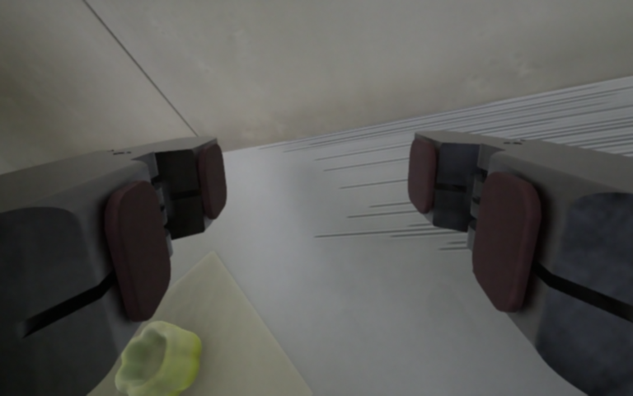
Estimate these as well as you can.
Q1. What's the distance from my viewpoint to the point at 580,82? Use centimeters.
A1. Roughly 28.6 centimeters.

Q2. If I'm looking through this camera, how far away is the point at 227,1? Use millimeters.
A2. 261 millimeters, roughly.

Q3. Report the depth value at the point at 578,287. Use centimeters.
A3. The depth is 5.3 centimeters.

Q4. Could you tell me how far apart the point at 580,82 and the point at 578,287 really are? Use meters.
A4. approx 0.337 meters

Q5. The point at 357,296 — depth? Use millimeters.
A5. 216 millimeters, roughly.

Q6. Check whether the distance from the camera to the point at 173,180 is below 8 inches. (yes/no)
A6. Yes.

